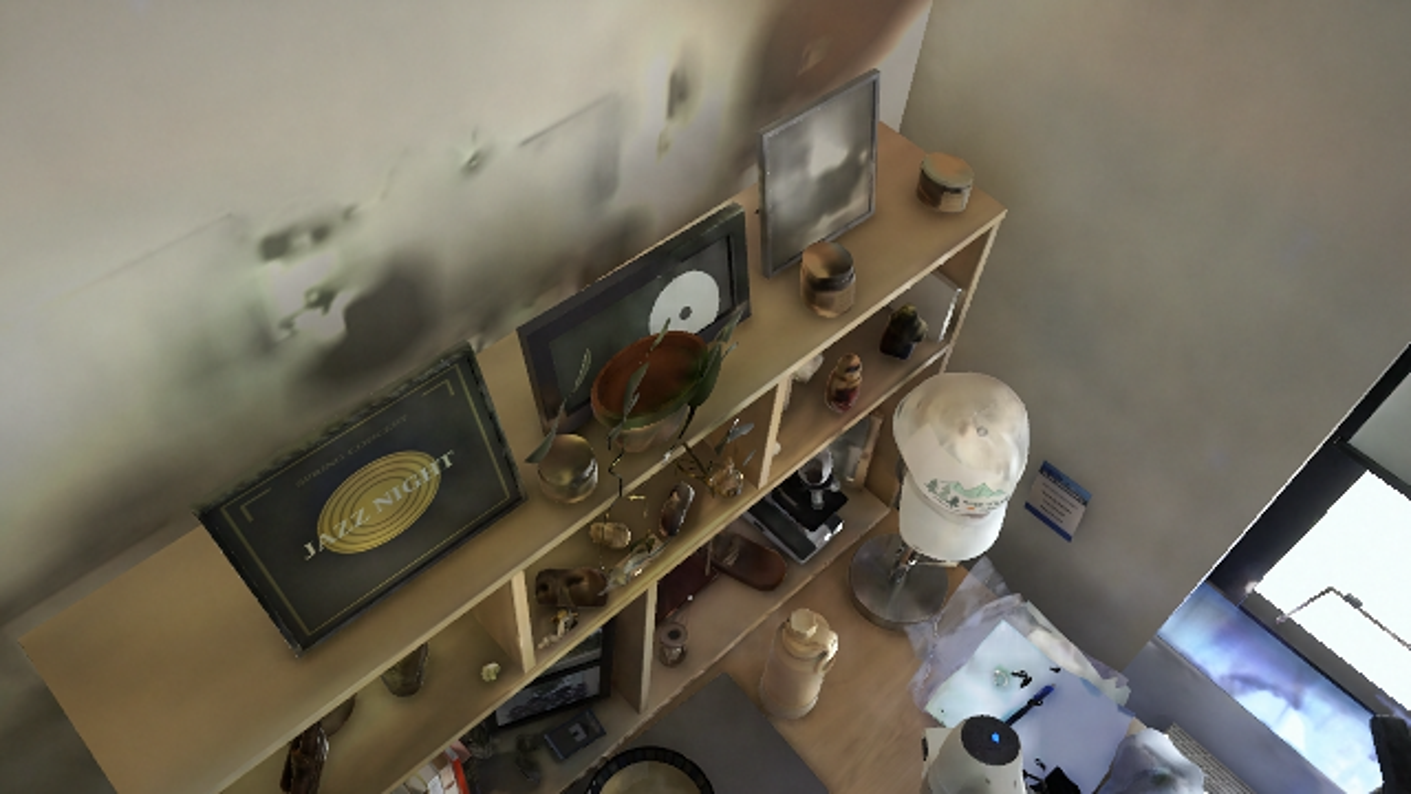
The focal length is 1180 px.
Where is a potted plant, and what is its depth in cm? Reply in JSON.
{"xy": [631, 378], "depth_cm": 122.4}
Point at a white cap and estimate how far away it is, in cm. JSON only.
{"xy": [946, 459], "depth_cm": 153.6}
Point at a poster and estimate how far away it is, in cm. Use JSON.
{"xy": [278, 517], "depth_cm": 102.5}
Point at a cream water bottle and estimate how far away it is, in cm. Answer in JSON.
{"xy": [792, 695], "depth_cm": 183.9}
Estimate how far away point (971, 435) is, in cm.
152.8
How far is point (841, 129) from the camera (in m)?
1.403
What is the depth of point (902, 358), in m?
1.731
